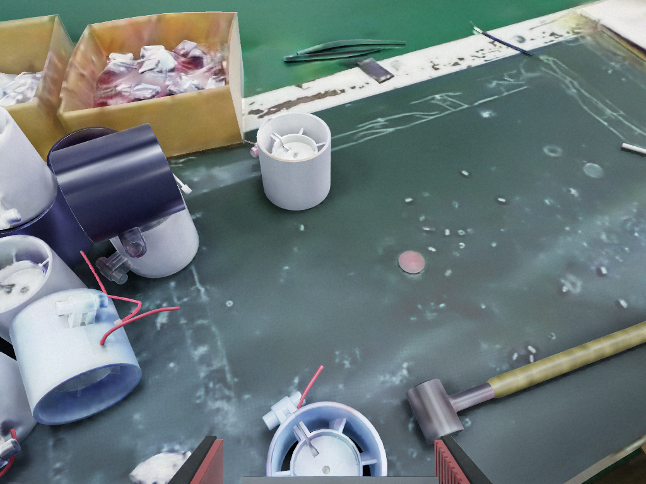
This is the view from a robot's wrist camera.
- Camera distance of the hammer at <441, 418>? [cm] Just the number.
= 24.5
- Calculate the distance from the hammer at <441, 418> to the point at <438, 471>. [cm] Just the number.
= 7.5
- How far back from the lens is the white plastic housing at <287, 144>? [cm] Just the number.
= 35.3
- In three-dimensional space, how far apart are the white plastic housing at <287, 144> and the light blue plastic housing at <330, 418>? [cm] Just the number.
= 21.3
